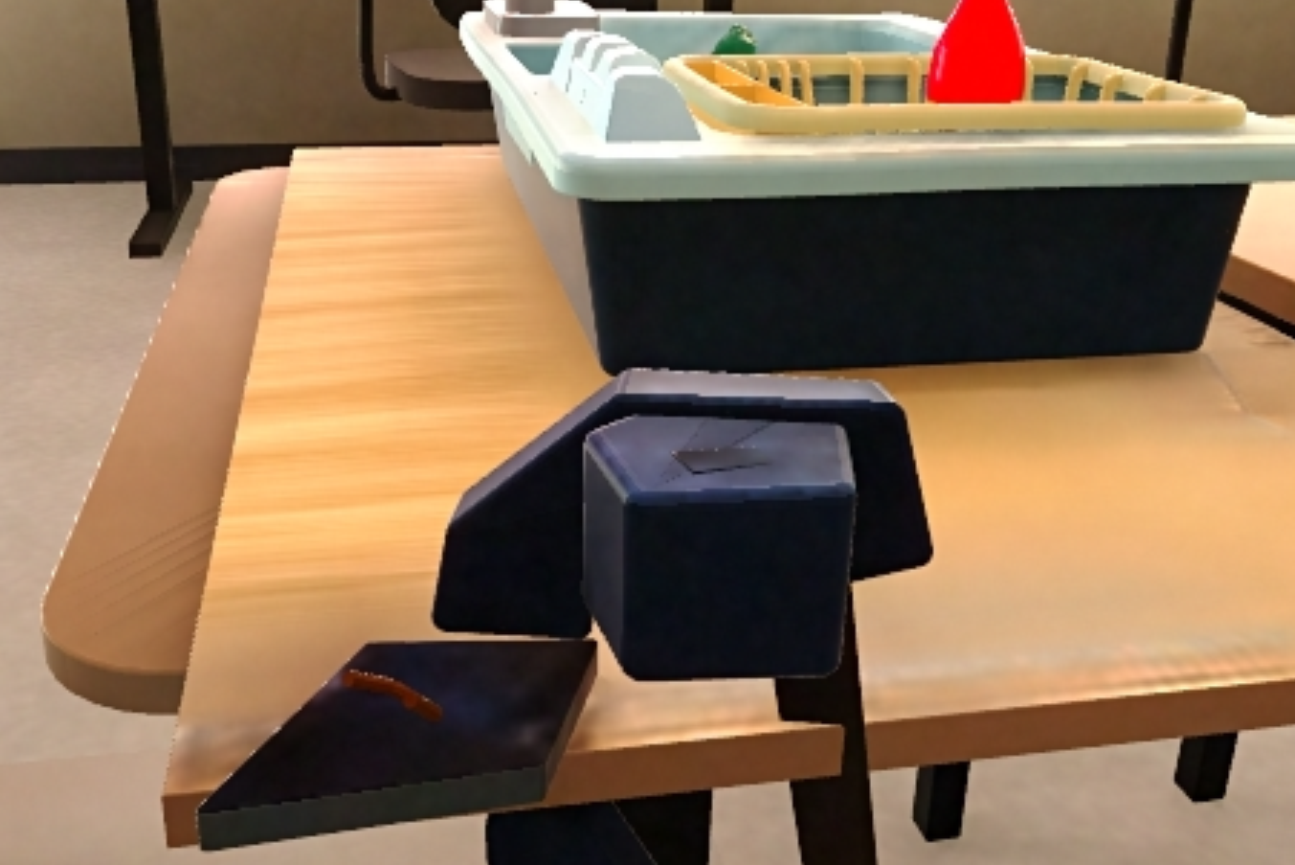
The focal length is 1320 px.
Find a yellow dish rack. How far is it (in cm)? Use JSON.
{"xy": [722, 79], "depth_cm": 52.1}
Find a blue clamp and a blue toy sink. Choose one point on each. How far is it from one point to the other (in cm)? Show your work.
Blue clamp: pixel (673, 501), depth ≈ 21.6 cm
Blue toy sink: pixel (1081, 251), depth ≈ 45.3 cm
Offset in the image plane ≈ 16.2 cm
Depth offset = 45.3 - 21.6 = 23.7 cm
Distance = √(offset in the image plane² + depth offset²) = √(16.2² + 23.7²) = 28.7 cm
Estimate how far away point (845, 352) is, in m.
0.456
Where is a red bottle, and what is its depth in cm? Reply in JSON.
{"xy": [966, 70], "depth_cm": 44.7}
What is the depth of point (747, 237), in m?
0.428
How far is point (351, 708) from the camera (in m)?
0.259
